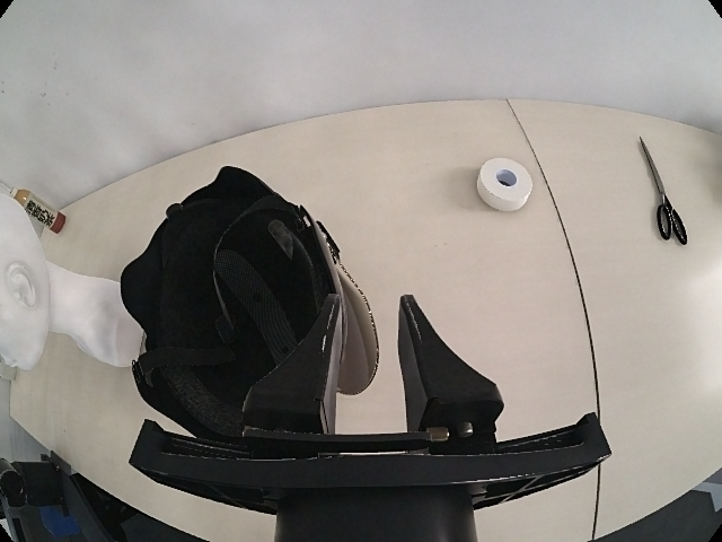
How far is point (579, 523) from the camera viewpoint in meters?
0.201

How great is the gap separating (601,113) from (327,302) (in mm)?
640

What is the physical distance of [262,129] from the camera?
51.3 centimetres

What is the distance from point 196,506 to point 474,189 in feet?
1.920

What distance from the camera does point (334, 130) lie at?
0.474 meters

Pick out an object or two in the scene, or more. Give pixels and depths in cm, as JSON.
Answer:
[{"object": "scissors", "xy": [662, 194], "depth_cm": 31.5}, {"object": "tape roll", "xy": [509, 169], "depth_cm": 35.9}, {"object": "tea bottle", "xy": [42, 213], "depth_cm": 50.3}]

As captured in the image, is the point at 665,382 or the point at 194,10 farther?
the point at 194,10

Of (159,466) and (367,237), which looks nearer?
(159,466)

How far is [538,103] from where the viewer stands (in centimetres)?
42.9

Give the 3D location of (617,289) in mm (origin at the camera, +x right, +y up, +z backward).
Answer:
(333, -24, -295)

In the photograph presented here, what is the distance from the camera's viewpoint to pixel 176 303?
11.90 inches

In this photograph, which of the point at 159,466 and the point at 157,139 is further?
the point at 157,139

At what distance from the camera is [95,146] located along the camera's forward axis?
0.457 meters

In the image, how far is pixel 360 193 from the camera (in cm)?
41.4

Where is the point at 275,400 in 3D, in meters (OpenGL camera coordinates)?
(-0.023, -0.035, -0.074)

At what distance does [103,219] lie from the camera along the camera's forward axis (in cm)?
53.4

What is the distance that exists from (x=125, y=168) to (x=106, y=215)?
0.394ft

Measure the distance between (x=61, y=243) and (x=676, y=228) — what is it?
1374mm
